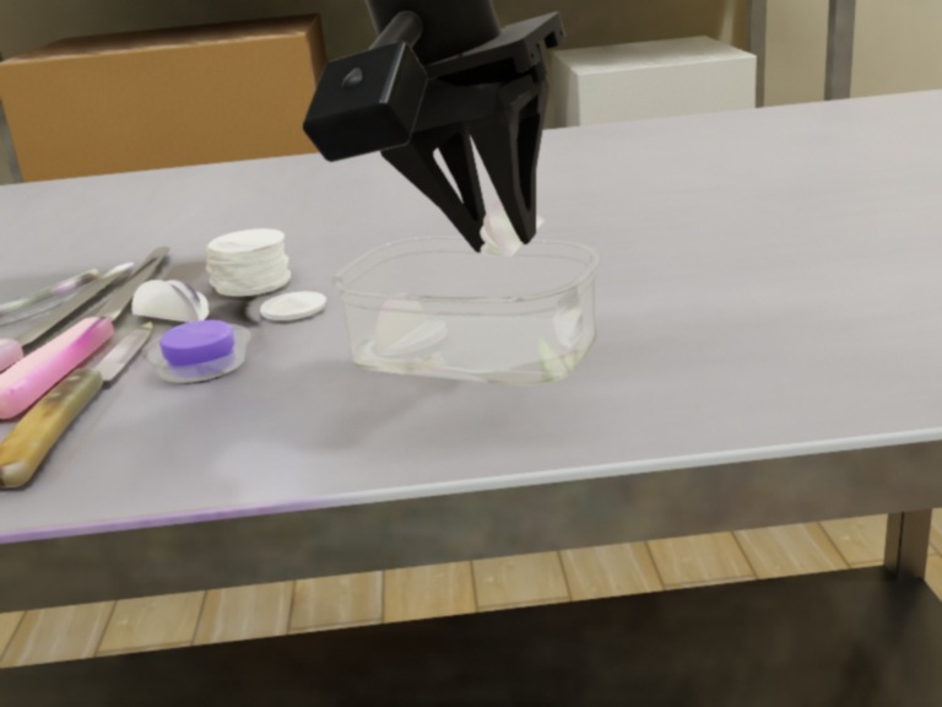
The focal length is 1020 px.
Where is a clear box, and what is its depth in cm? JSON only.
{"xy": [485, 313], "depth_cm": 50.1}
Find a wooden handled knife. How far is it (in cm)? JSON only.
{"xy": [53, 416], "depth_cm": 50.1}
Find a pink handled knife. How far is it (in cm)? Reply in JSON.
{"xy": [22, 389], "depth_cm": 53.0}
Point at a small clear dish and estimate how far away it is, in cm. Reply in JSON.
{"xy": [153, 349], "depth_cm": 57.5}
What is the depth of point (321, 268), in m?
0.718
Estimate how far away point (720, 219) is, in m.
0.742
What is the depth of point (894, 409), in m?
0.460
